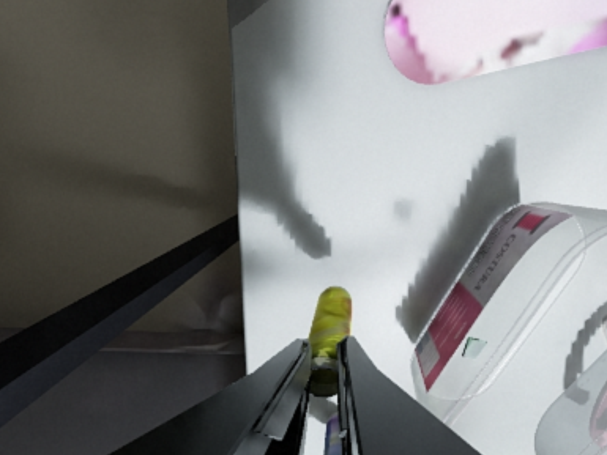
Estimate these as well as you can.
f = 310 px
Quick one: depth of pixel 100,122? 102.5 cm
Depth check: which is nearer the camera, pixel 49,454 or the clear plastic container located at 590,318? the clear plastic container located at 590,318
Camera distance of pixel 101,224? 110.6 cm
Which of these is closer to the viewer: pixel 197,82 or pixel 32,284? pixel 197,82
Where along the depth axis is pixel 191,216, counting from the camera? 104.9 cm
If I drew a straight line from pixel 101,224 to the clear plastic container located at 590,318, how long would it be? 123.4 cm
